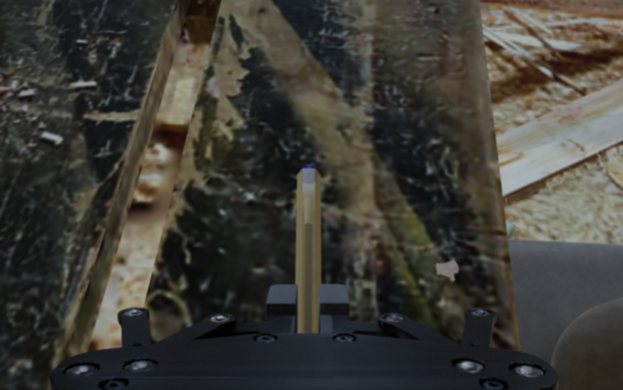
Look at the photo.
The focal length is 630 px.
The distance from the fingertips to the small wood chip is 13.8 centimetres.
